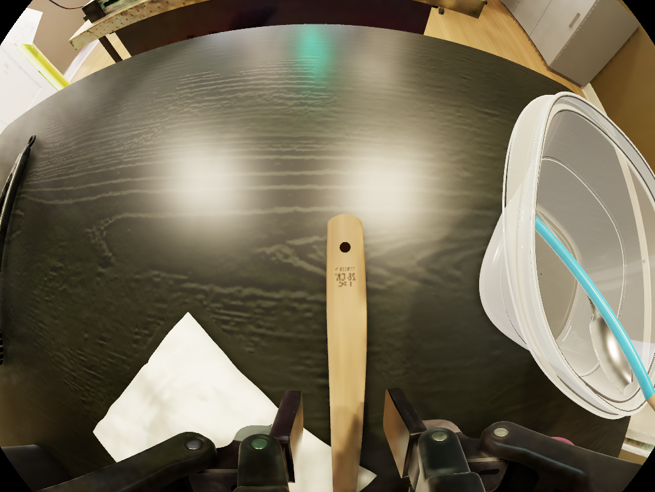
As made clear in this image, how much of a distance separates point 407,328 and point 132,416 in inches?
8.00

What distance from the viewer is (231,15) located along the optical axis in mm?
232

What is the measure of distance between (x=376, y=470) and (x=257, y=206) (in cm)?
18.6

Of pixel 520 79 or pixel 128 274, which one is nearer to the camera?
pixel 128 274

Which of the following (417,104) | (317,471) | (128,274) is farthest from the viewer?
(417,104)

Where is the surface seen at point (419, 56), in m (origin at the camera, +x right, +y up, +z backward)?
(0.088, 0.179, -0.195)

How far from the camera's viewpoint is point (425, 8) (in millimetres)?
199

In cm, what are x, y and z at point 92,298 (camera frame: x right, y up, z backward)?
(-18.6, -4.2, -14.8)

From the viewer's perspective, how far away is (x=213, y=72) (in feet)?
0.635

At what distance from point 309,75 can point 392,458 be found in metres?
0.287

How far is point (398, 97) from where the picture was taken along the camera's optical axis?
182 millimetres

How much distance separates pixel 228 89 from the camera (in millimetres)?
187

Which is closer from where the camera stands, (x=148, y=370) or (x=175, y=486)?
(x=175, y=486)

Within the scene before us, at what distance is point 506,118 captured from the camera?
180 millimetres

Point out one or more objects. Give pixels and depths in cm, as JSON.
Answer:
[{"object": "wooden spoon", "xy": [338, 285], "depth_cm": 14.6}, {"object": "blue pencil", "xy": [574, 266], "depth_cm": 10.7}]

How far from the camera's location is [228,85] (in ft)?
0.617

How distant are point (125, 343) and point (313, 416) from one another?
0.458ft

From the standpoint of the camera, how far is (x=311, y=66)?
0.191 metres
